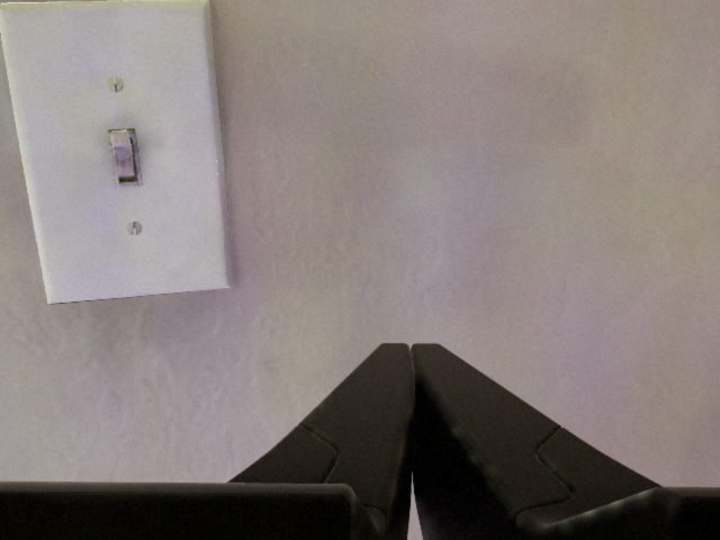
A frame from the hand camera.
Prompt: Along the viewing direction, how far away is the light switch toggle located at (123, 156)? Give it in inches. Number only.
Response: 12.3

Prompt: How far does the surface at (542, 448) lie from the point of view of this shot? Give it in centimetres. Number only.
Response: 7.1

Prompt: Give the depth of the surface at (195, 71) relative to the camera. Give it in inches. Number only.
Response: 12.2

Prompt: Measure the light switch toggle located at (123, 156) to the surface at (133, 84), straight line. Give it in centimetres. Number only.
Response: 2.9

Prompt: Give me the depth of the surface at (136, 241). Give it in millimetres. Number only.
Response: 331

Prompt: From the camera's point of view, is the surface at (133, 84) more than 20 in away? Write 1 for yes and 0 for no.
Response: 0

